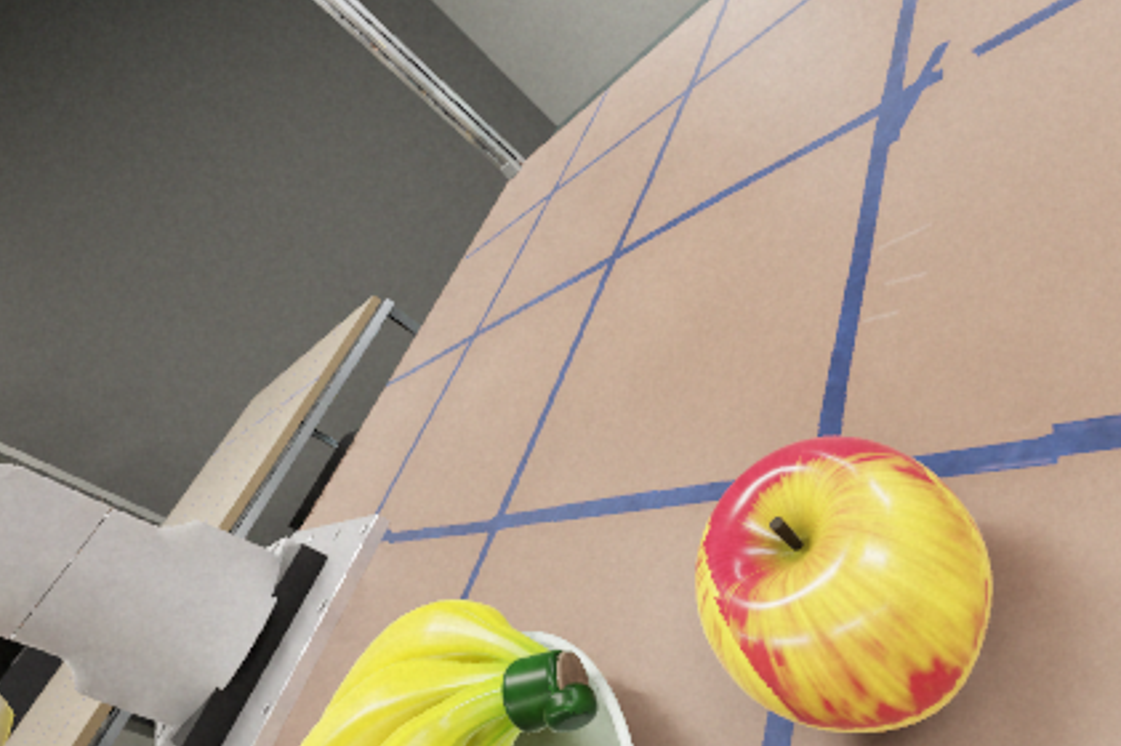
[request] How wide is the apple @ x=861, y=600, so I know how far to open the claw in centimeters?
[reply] About 7.1 centimetres
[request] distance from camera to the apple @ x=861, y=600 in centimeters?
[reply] About 14.4 centimetres
